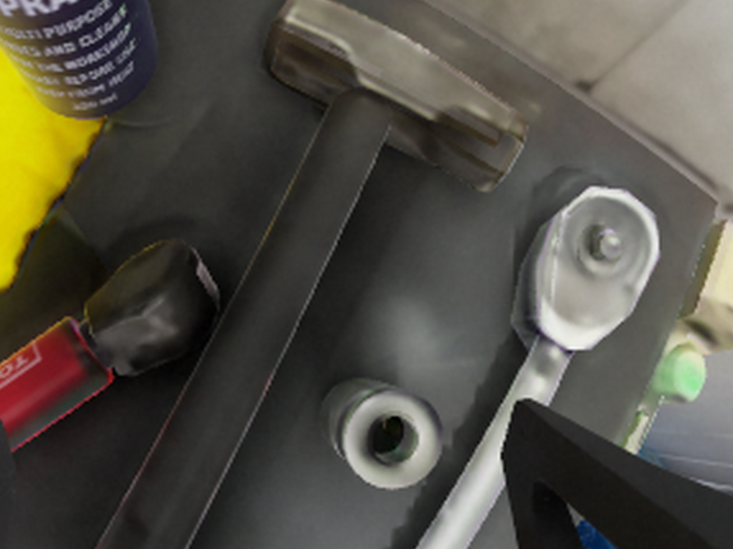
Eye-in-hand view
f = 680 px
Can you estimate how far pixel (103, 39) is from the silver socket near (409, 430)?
16 centimeters.
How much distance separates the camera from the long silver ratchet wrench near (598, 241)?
24 centimeters.
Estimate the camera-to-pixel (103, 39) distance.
19 centimeters.
